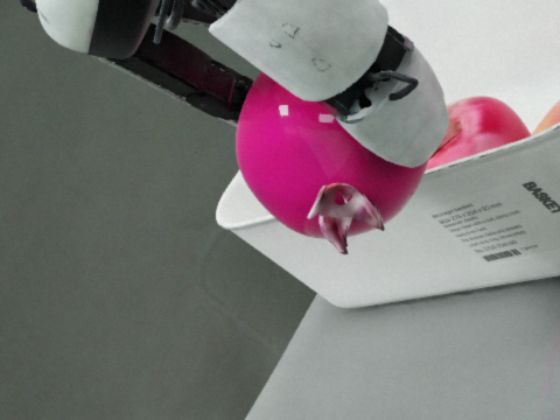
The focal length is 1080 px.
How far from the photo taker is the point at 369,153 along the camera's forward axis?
1.286 feet

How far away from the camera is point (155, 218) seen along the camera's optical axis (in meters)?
0.84

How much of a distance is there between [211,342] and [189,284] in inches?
1.94

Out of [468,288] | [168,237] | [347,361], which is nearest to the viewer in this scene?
[468,288]

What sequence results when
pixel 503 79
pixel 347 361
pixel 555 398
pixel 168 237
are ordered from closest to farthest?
pixel 555 398 → pixel 347 361 → pixel 503 79 → pixel 168 237

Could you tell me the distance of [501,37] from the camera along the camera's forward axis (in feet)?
2.19

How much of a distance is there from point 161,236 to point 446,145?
33.8 centimetres

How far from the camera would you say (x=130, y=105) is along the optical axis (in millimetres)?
842

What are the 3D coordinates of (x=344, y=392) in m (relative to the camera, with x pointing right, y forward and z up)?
(0.035, 0.579, -0.098)

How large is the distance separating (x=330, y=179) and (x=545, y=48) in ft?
1.02

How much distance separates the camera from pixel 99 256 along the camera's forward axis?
804 millimetres

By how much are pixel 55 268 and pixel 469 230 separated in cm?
37.2

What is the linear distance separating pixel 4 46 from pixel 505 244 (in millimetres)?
433

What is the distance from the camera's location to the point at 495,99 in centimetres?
57.0

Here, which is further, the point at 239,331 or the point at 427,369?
the point at 239,331

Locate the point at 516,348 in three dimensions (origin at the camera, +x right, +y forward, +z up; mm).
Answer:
(111, 506, -65)

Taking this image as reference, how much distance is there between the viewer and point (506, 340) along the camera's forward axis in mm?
515

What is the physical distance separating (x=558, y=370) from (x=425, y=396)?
77mm

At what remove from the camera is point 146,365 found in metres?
0.81

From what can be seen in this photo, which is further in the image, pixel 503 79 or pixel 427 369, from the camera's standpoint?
pixel 503 79

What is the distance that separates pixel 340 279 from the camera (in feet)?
1.97

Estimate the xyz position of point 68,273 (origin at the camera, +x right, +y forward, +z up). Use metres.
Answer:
(-0.153, 0.786, -0.046)

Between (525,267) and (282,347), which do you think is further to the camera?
(282,347)
